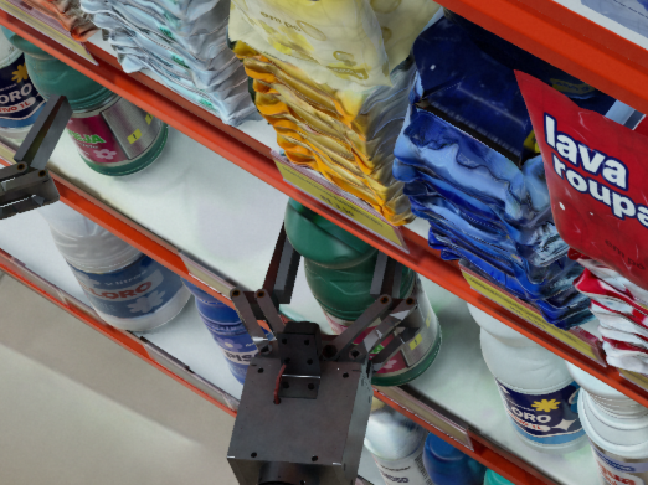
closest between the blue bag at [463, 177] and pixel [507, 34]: pixel [507, 34]
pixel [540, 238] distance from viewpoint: 5.6 ft
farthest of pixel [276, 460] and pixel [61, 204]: pixel [61, 204]
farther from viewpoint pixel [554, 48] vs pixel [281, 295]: pixel [281, 295]
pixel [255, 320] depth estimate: 6.6 ft
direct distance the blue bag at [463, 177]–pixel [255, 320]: 1.1 ft
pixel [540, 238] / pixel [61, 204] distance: 3.0 ft
